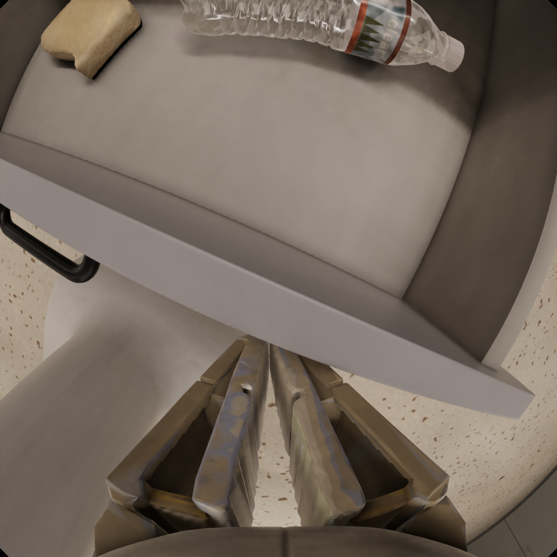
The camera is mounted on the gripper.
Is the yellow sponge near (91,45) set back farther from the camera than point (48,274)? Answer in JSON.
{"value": false}
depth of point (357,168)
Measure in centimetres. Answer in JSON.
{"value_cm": 17.9}
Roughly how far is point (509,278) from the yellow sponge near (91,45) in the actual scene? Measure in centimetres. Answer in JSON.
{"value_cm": 33.5}
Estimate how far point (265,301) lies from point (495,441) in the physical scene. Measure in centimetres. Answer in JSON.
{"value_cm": 132.1}
